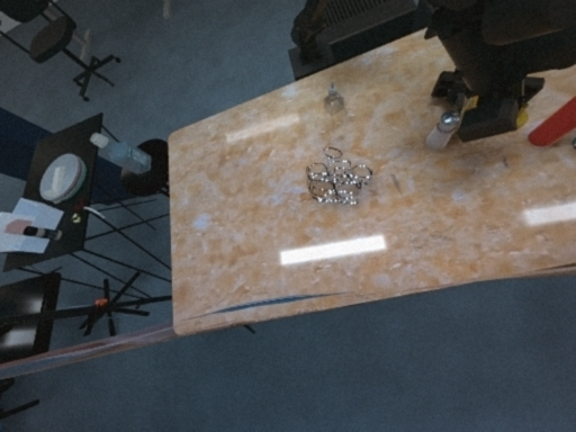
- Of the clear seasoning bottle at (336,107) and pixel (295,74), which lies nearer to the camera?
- the clear seasoning bottle at (336,107)
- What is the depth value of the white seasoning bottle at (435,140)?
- 49.8 cm
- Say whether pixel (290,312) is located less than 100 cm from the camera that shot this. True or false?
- true
